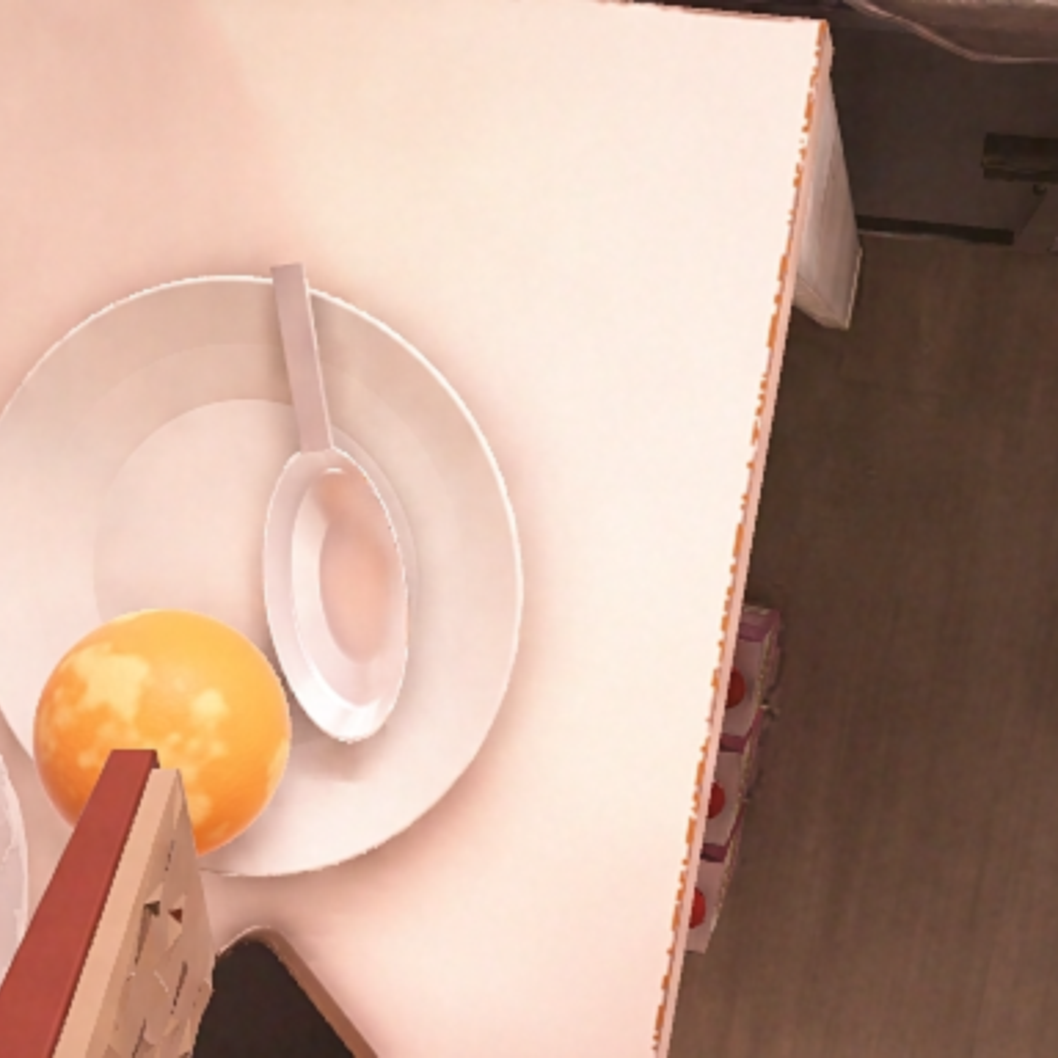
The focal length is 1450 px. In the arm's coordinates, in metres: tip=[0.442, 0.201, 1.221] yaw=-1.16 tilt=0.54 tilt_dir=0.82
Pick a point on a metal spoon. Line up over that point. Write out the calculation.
Metal spoon: at (354, 599)
Where the gripper would land: (883, 446)
Gap right in the image ≈ -0.153 m
Gap up in the image ≈ -0.026 m
Image right, in the arm's axes = (cos(yaw), sin(yaw)) = (cos(-1.16), sin(-1.16)) = (0.399, -0.917)
Image up, in the arm's axes = (-sin(yaw), cos(yaw)) = (0.917, 0.399)
Move = gap right * image right + gap up * image up = -0.153 * (0.399, -0.917) + (-0.026) * (0.917, 0.399) = (-0.085, 0.130) m
New position = tip + move = (0.442, 0.201) + (-0.085, 0.130) = (0.357, 0.331) m
Length of the move = sqrt((-0.085)^2 + 0.130^2) = 0.155 m
Lined up already (within 0.02 m)? 0.155 >= 0.02, so no
